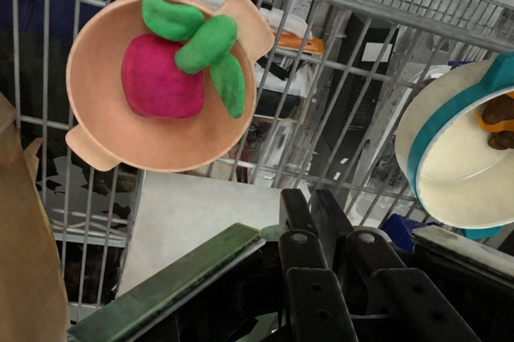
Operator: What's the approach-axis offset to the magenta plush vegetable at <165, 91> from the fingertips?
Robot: 11.0 centimetres
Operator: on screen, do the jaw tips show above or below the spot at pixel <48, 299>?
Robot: Above
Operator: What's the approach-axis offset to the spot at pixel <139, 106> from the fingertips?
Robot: 12.6 centimetres
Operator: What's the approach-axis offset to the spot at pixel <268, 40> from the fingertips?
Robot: 10.8 centimetres
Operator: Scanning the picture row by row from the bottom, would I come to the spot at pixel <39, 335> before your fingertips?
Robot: Yes
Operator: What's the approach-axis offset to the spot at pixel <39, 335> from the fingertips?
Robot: 17.1 centimetres
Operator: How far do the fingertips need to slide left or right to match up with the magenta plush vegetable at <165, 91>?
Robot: 7.1 centimetres left
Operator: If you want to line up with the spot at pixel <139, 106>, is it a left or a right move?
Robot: Left
